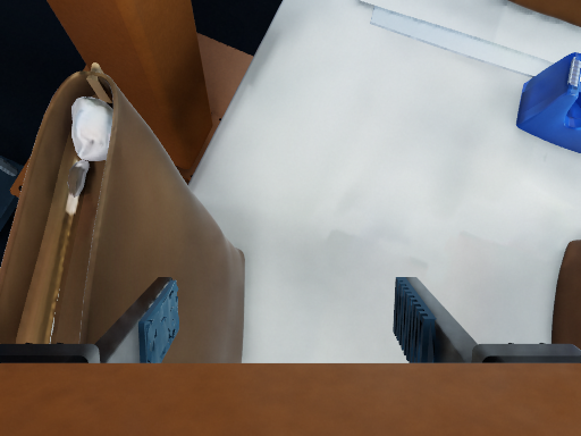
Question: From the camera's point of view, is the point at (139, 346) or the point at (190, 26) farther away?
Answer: The point at (190, 26).

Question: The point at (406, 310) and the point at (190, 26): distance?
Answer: Approx. 67.0 centimeters.

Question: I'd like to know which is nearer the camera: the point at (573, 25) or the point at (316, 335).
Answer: The point at (316, 335).

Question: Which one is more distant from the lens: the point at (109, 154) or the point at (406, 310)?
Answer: The point at (109, 154).

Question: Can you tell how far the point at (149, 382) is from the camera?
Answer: Approx. 9.2 centimeters.

